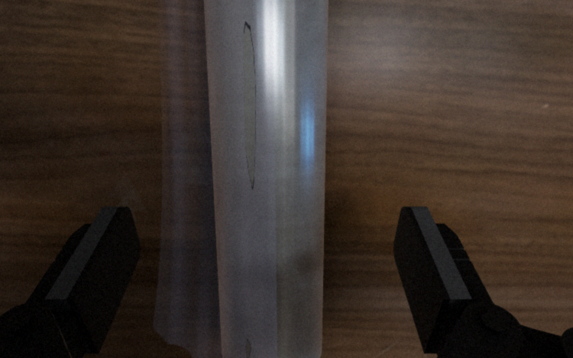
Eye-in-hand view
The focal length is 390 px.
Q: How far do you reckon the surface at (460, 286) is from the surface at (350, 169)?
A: 0.091m
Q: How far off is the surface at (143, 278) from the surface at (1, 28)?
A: 0.125m
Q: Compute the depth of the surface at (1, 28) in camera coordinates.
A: 0.163m
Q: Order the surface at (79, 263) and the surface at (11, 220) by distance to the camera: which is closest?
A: the surface at (79, 263)
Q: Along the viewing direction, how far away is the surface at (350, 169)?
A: 0.177m
